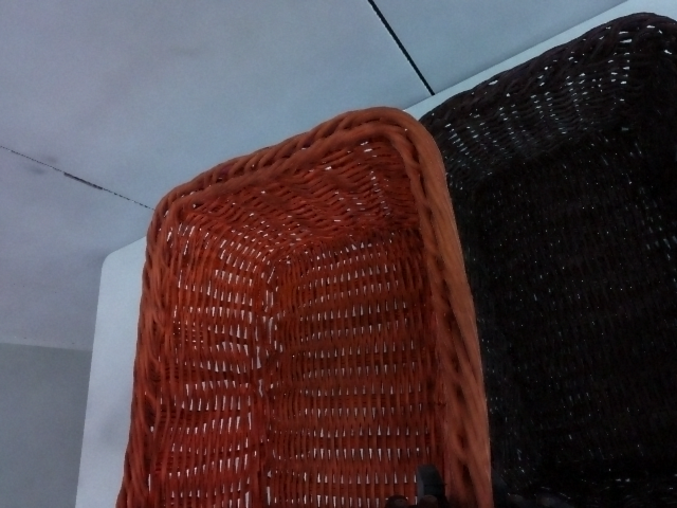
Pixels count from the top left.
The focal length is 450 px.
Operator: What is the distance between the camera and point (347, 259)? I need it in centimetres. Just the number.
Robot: 29.5
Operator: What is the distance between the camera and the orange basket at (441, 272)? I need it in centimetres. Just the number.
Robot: 18.1
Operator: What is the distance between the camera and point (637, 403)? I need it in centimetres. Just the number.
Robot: 29.0
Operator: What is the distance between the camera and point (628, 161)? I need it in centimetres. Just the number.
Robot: 33.3
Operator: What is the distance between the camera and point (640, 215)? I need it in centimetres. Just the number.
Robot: 32.0
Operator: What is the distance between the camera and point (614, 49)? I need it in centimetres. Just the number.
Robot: 29.0
